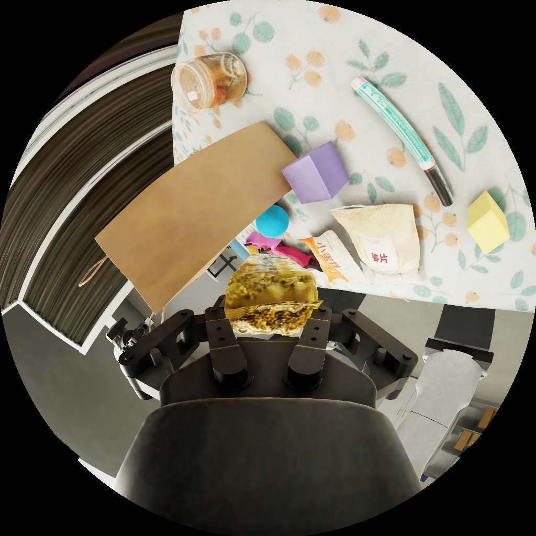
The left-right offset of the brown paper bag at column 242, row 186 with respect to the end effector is 30 mm to the left.
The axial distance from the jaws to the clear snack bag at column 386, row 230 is 39 mm.
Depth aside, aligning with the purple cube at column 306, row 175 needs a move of 41 mm to the right and 116 mm up.
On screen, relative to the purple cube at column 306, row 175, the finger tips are lower.
